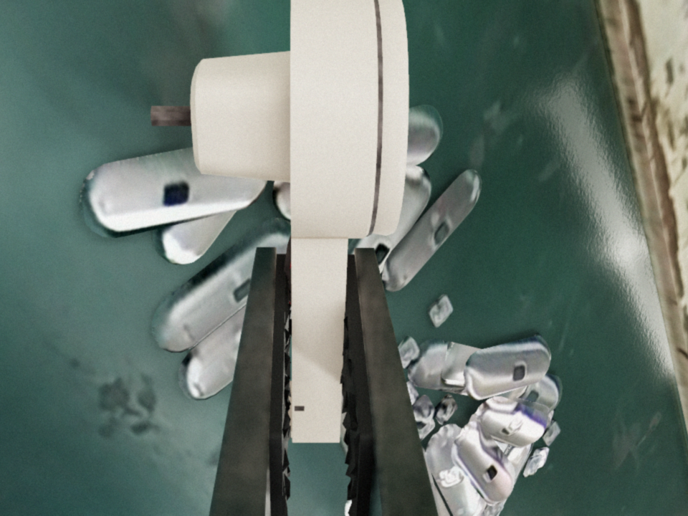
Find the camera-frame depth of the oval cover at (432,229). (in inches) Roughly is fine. 11
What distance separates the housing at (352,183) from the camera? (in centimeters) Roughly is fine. 13
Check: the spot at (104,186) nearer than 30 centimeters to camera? Yes
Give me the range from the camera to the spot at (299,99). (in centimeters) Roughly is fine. 13
